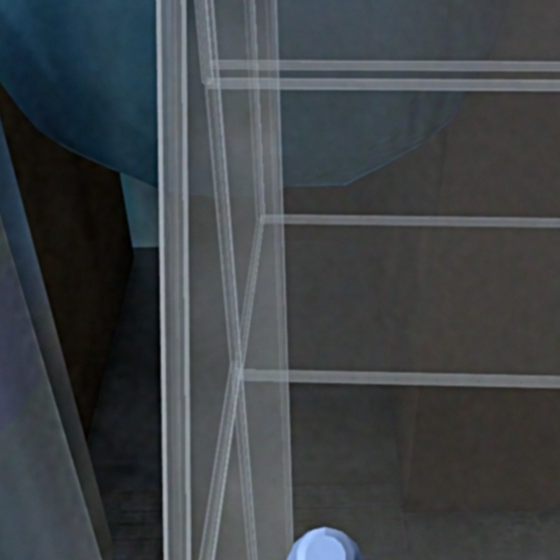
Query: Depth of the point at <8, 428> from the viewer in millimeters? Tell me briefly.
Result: It's about 195 mm away.
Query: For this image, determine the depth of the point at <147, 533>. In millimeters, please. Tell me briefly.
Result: Looks like 455 mm.
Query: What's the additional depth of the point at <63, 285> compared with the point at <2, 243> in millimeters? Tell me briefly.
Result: Around 275 mm deeper.
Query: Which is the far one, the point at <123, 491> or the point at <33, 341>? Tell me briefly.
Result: The point at <123, 491> sits farther back.
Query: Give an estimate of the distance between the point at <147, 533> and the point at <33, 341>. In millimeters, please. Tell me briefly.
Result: They're about 280 mm apart.
